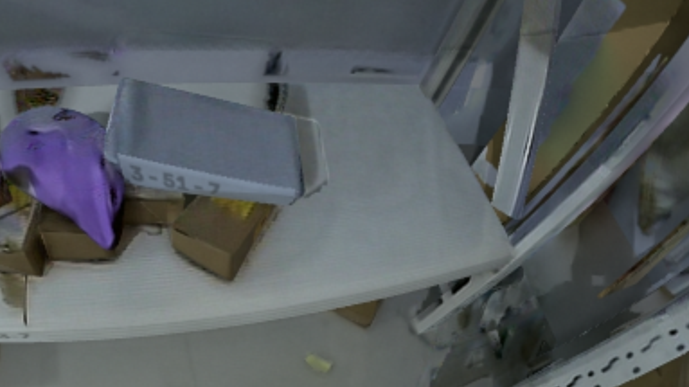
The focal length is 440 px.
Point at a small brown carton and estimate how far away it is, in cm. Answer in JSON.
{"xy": [205, 242], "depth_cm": 46.7}
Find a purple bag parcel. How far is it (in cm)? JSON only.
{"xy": [56, 168], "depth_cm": 43.3}
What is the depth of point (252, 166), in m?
0.488
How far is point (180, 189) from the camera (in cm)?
48.2
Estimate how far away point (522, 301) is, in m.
1.030
